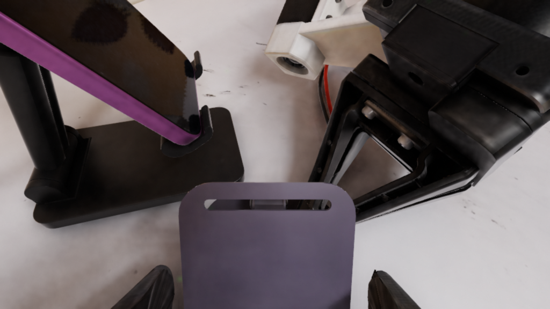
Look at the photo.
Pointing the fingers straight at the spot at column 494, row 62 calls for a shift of 0.06 metres to the right and 0.08 metres up.
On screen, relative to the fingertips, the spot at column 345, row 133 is higher.
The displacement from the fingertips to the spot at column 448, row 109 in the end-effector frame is 0.05 metres to the right, 0.06 metres up and 0.01 metres forward.
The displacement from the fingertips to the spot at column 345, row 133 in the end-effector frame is 0.03 metres to the right, 0.04 metres up and 0.05 metres forward.
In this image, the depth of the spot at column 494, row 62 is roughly 0.07 metres.
